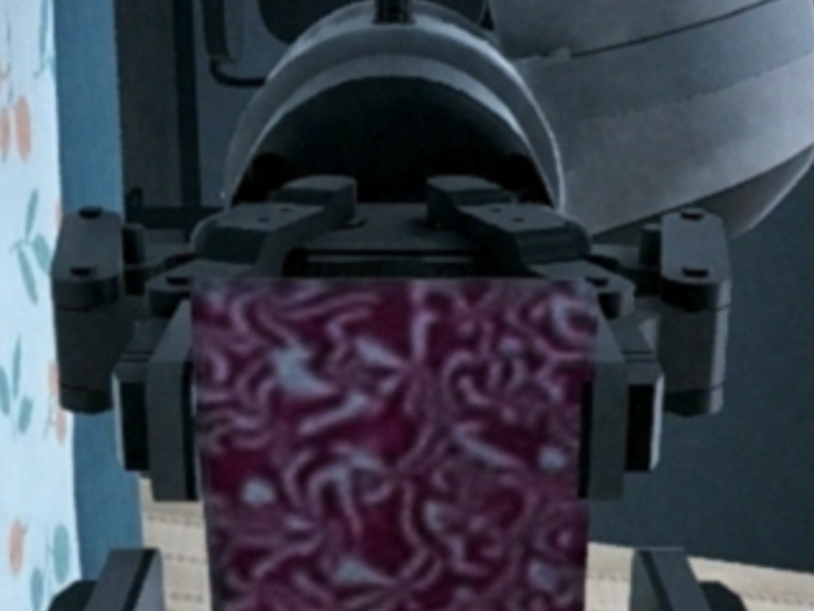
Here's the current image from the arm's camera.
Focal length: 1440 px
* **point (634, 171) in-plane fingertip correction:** 7cm right, then 2cm up
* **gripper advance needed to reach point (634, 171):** 22cm
